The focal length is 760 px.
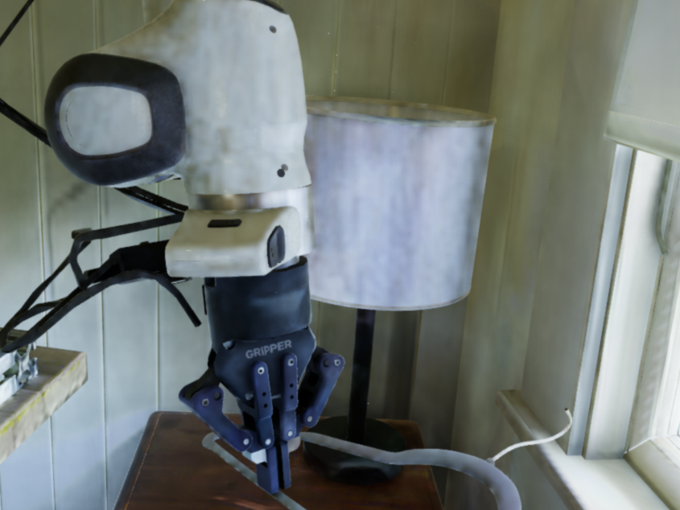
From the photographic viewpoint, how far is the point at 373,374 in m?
1.232

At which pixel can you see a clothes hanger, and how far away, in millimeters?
(493,479), 545 millimeters

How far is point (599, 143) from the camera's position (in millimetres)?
730

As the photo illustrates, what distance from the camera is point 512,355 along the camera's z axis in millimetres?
1010

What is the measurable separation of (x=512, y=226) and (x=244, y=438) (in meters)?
0.595

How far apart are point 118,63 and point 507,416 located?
2.010 feet

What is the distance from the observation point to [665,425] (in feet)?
2.401

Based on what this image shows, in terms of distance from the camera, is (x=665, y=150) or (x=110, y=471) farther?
(x=110, y=471)

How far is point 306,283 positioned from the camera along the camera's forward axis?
53.5 centimetres

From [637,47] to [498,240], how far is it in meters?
0.470

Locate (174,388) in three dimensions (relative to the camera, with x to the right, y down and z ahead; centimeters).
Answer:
(-26.2, 21.1, 119.6)

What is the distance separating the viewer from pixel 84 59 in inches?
19.60

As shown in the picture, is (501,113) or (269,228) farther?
(501,113)

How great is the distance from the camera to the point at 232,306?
514 millimetres

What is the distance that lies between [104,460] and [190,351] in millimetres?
235

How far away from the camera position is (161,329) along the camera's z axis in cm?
116.6

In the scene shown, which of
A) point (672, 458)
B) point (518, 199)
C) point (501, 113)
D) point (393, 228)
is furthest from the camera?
point (501, 113)

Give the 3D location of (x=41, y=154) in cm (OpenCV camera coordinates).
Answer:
(-42.0, -14.2, 107.1)
